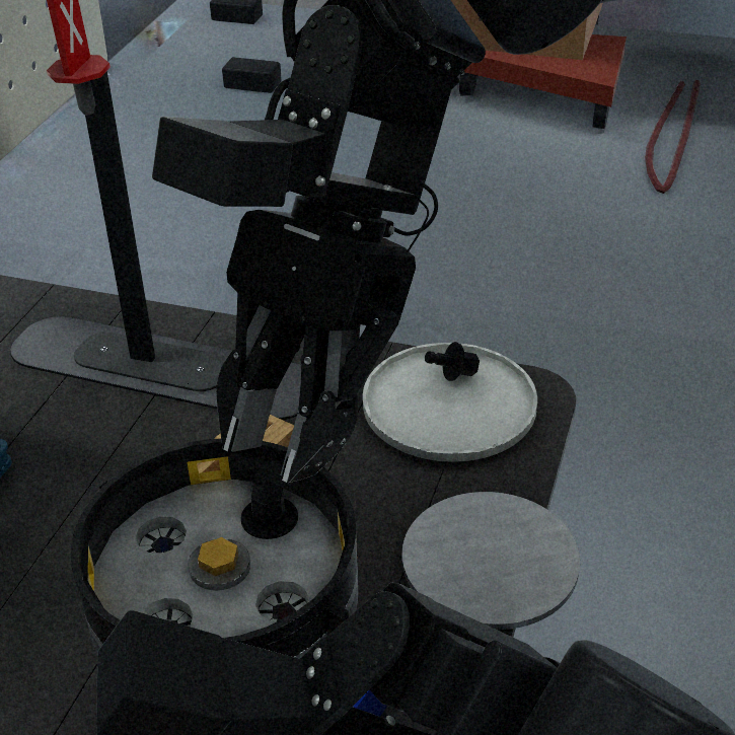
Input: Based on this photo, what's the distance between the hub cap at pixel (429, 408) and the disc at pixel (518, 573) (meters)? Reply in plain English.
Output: The distance of the hub cap at pixel (429, 408) from the disc at pixel (518, 573) is about 0.188 m.
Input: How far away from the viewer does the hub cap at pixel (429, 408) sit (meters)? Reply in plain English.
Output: The distance between the lens and the hub cap at pixel (429, 408) is 0.912 m.
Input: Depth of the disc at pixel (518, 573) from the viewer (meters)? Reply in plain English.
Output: The disc at pixel (518, 573) has a depth from the camera of 0.768 m.
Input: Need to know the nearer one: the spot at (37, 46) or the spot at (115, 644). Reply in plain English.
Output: Depth-wise, of the spot at (37, 46) and the spot at (115, 644), the nearer is the spot at (115, 644).
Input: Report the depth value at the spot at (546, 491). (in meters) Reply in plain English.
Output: The spot at (546, 491) is at a depth of 0.840 m.
